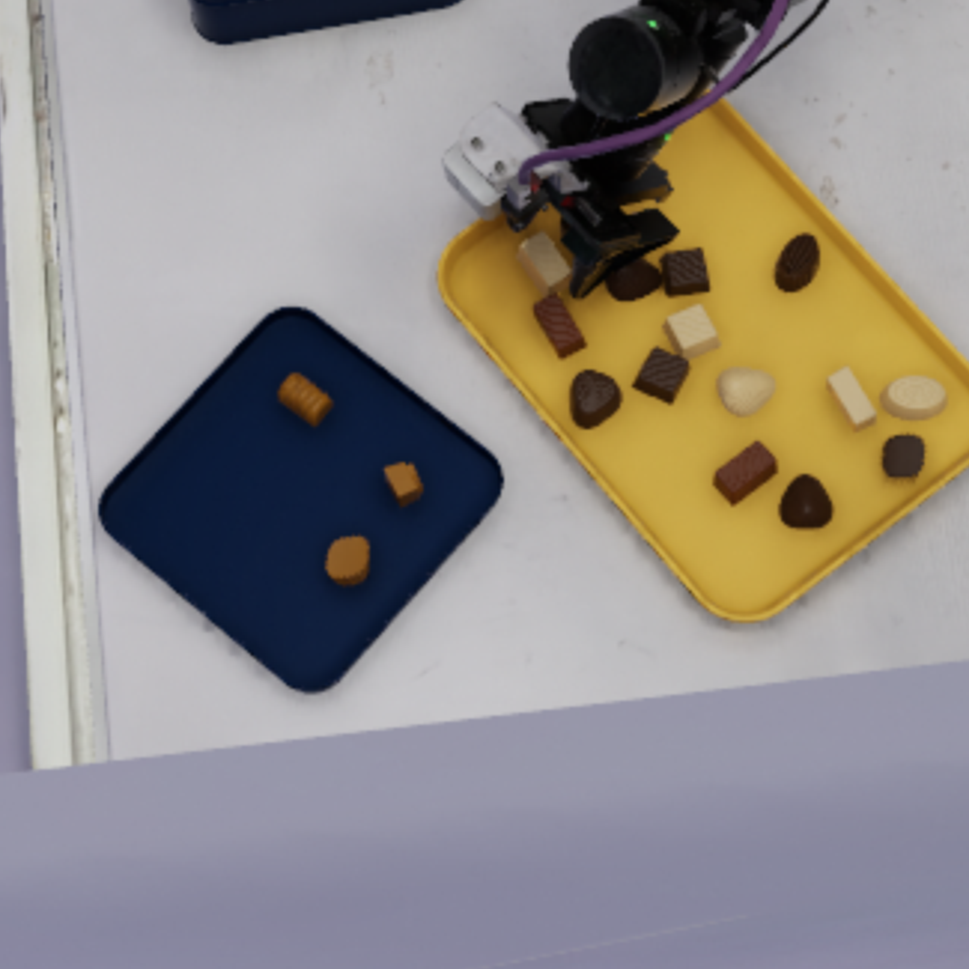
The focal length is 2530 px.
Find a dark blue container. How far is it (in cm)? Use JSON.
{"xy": [242, 460], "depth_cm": 154.3}
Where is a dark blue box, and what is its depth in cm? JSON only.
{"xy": [266, 22], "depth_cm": 161.9}
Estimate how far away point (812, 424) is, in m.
1.524
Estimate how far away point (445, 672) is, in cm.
149.4
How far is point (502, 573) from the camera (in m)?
1.511
